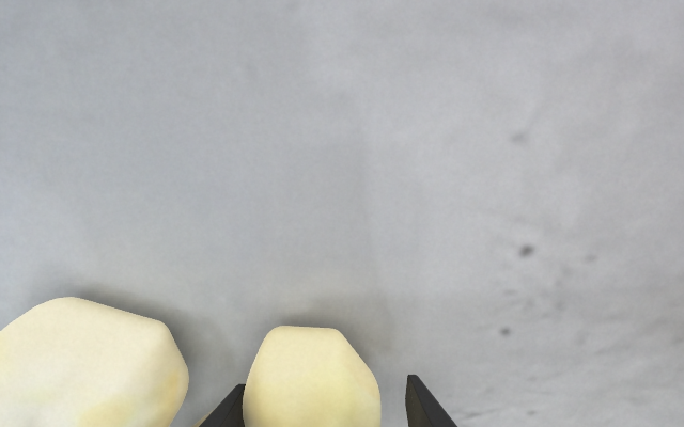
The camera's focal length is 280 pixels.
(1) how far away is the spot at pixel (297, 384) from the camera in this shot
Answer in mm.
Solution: approximately 80 mm
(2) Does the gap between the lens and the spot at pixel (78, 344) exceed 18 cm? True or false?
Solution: false
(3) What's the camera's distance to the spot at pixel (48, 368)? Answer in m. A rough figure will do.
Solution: approximately 0.08 m
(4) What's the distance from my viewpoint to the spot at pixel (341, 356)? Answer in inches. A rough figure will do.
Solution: approximately 3 in
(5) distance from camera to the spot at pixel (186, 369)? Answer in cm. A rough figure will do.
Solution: approximately 11 cm
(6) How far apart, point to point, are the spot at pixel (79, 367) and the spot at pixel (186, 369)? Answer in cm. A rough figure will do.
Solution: approximately 3 cm
